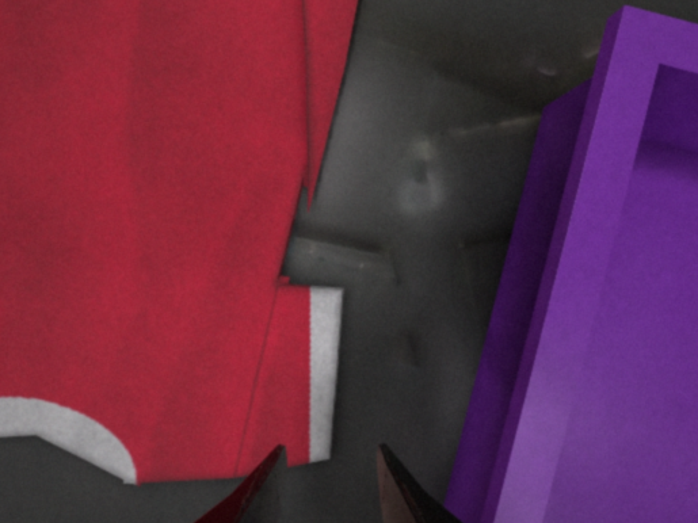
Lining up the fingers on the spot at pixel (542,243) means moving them 12.0 centimetres right and 5.3 centimetres up.
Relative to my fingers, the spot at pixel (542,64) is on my right.
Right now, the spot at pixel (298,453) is 10.3 centimetres from the gripper tips.
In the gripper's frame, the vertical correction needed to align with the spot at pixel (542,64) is 15.8 centimetres up.
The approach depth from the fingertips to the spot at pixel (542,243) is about 7.3 centimetres.
